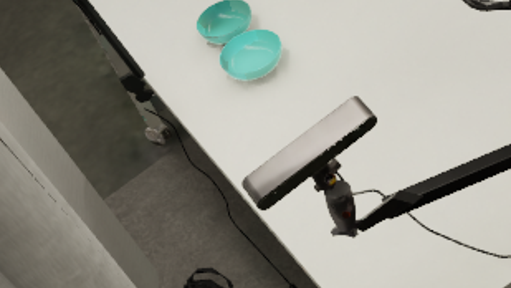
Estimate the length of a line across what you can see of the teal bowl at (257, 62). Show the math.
Physical size ≈ 15.0 cm
Opposite edges: (223, 69), (280, 40)
Apparent size = sqrt((280 - 223)^2 + (69 - 40)^2) = 64 px
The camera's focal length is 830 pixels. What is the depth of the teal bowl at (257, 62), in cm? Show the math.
Distance = focal length * physical size / apparent size = 830 * 15.0 / 64 = 194.5 cm
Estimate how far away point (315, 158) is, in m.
0.945
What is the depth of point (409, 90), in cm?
174.8
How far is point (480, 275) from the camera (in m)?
1.432
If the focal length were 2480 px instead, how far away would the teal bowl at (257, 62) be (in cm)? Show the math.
Distance = focal length * physical size / apparent size = 2480 * 15.0 / 64 = 581.2 cm
